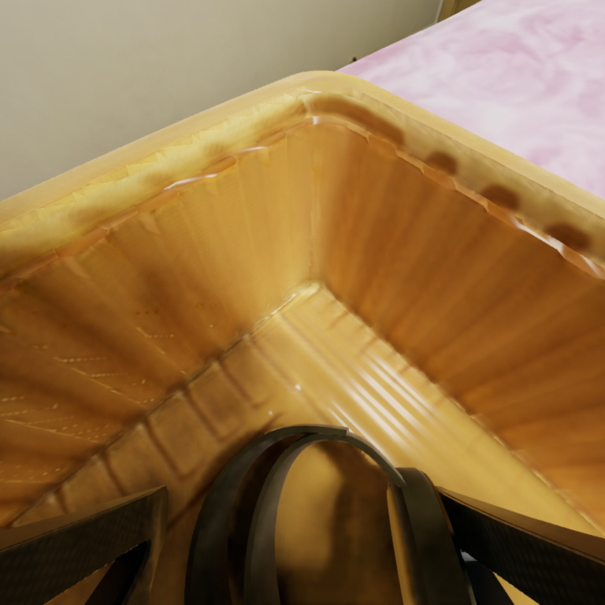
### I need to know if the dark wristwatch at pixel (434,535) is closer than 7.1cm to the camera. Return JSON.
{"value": true}

